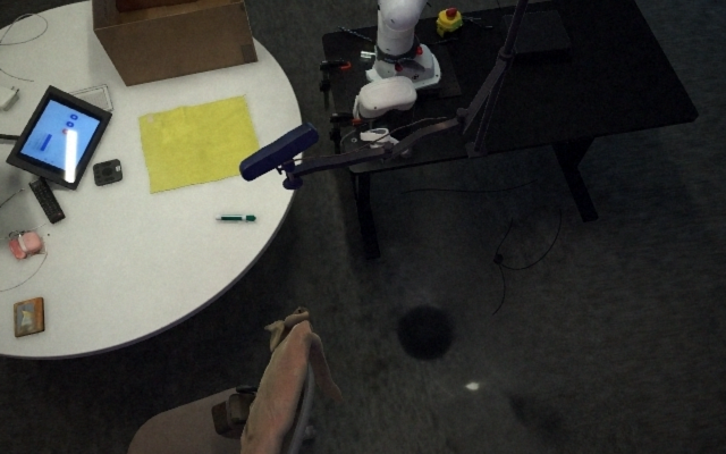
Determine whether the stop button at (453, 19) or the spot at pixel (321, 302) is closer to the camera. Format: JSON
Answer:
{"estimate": "stop button at (453, 19)"}
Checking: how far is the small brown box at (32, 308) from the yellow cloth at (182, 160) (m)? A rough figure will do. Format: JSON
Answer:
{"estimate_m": 0.6}
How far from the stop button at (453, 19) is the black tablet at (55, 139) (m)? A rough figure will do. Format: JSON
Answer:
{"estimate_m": 1.4}
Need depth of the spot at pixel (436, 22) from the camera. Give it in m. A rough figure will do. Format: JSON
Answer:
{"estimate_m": 2.0}
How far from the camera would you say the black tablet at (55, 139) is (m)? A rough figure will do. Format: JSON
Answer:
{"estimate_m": 1.8}
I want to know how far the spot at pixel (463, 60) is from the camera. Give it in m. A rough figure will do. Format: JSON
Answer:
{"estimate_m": 2.0}
